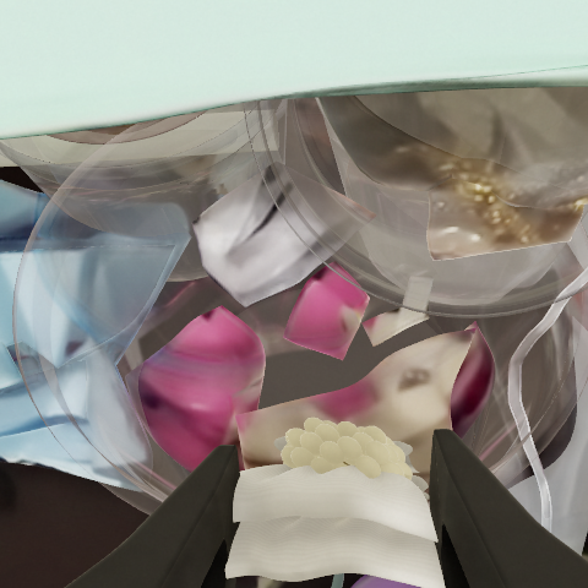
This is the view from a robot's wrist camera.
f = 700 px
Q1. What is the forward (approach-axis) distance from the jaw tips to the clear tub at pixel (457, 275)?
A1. 91 mm

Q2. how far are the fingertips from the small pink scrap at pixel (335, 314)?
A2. 147 mm

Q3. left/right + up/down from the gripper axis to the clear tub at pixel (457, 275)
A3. 34 mm to the right, 13 mm down

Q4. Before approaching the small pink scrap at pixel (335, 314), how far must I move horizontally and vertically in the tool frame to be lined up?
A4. 3 mm to the left, 54 mm down

